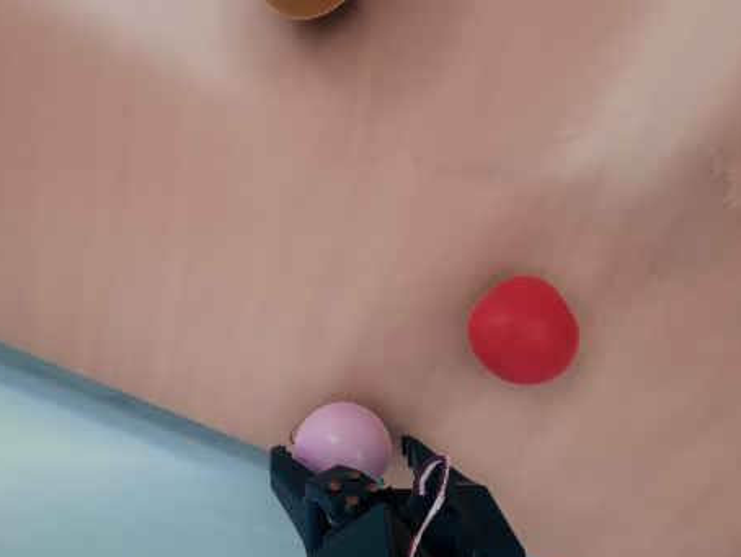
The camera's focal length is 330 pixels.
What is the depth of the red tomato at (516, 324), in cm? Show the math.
Real size ≈ 4.8 cm
Edges: (492, 287), (553, 378)
Size in the image = √((553 - 492)² + (378 - 287)²) = 110 px
Distance from the camera = focal length · real size / size in the image = 330 · 4.8 / 110 = 14.4 cm
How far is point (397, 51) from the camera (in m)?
0.16
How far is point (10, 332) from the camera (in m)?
0.24
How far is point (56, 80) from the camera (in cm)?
18.4
